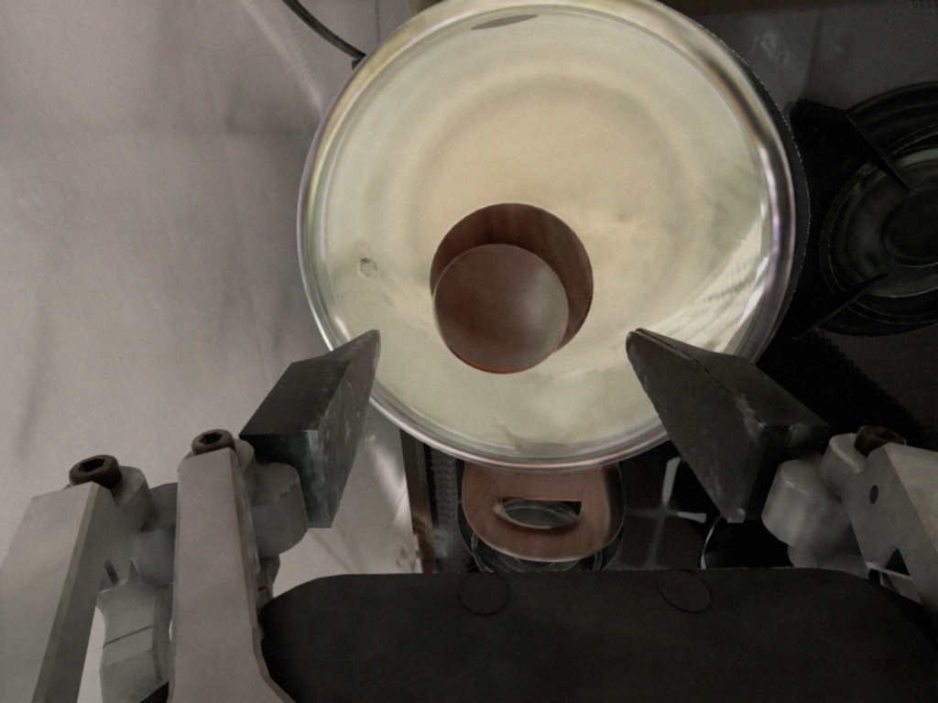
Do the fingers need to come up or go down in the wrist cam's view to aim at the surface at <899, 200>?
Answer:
up
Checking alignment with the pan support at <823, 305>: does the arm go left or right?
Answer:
right
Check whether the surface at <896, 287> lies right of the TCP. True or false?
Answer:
true
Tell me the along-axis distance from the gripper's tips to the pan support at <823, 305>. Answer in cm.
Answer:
13.9 centimeters
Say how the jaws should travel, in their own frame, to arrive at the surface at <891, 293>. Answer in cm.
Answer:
right by 24.7 centimeters, down by 3.3 centimeters, forward by 14.4 centimeters
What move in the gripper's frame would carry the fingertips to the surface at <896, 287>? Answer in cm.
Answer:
right by 24.8 centimeters, down by 3.0 centimeters, forward by 14.4 centimeters
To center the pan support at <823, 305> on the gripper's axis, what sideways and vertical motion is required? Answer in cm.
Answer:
right by 20.4 centimeters, down by 3.9 centimeters
